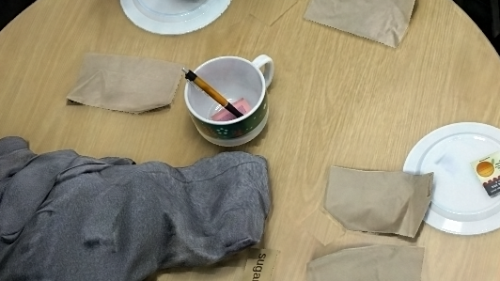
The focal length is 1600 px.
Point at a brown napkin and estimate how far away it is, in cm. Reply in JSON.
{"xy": [102, 87], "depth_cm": 246.2}
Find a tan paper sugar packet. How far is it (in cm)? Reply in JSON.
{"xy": [256, 267], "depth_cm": 225.9}
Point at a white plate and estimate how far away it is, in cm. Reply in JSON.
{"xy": [453, 183], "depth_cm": 229.3}
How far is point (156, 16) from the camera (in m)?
2.521
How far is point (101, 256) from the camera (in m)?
2.212
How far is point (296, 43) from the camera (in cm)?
247.6
